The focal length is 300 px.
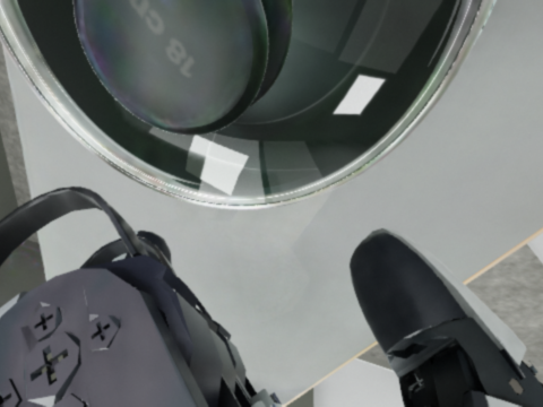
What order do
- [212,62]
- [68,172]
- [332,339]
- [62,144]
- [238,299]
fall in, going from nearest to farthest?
[212,62] → [62,144] → [68,172] → [238,299] → [332,339]

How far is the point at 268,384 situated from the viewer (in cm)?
71.2

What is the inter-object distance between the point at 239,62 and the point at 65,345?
7.2 centimetres

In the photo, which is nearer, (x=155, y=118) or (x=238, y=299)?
(x=155, y=118)

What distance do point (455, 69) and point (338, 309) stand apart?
17.15 inches

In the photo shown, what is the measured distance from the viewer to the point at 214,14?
69 millimetres

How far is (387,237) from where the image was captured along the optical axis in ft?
0.36

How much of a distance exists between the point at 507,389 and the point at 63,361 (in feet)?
0.30

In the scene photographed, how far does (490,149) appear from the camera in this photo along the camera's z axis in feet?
1.00

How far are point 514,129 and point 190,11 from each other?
326 mm

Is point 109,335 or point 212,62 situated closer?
point 109,335

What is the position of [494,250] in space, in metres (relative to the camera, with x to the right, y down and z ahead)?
(0.265, 0.056, 0.384)

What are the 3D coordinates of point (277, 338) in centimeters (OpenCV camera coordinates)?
(0.9, 25.8, 57.1)

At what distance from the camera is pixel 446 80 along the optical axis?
0.12 m

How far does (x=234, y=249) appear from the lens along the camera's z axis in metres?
0.43

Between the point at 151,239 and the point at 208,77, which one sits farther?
the point at 151,239

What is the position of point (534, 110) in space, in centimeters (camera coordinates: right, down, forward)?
(22.5, -8.1, 27.9)

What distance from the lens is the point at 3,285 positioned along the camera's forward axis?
1.45 meters

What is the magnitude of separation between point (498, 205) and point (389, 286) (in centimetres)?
32.1

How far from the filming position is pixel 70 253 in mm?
472

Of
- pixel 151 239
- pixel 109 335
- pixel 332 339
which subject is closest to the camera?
pixel 109 335

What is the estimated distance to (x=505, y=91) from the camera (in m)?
0.27

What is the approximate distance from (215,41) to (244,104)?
17mm
